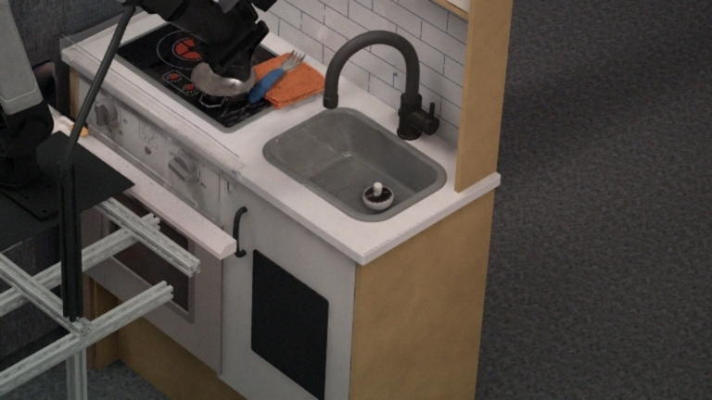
What's the straight distance from the blue-handled fork at 266,81 over to the oven knob at 187,166? No need to be exact.
Answer: approx. 0.2 m
Depth to the blue-handled fork at 266,81, please. No need to be exact.
Answer: approx. 3.7 m
The tap lever at 432,121 and the spot at pixel 704,123: distance? No need to be exact.
Answer: approx. 1.3 m
